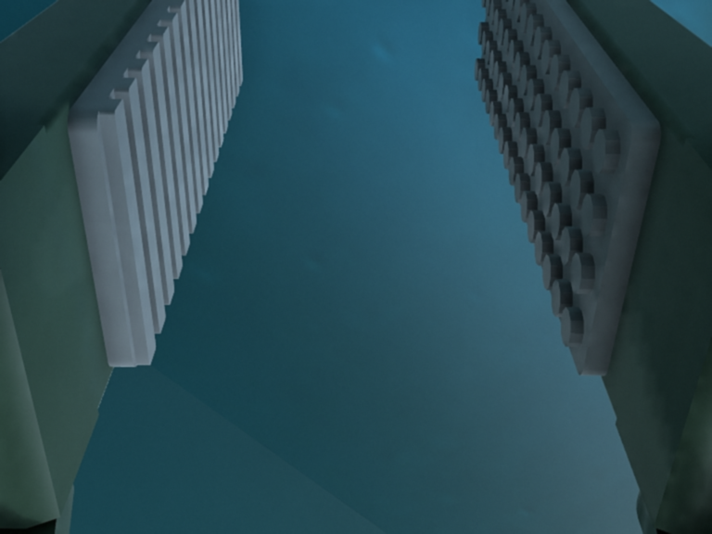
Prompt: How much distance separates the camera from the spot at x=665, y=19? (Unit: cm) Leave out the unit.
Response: 7.4

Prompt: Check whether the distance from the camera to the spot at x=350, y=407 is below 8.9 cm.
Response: No.

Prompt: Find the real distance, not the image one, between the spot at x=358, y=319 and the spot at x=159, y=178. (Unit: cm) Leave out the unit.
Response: 13.2

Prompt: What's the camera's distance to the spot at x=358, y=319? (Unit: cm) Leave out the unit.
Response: 20.0

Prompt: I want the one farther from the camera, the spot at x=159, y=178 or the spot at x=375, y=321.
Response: spot at x=375, y=321

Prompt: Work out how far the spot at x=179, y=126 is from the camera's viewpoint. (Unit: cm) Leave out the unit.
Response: 8.0

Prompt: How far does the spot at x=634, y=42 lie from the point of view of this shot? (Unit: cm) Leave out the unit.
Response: 6.8

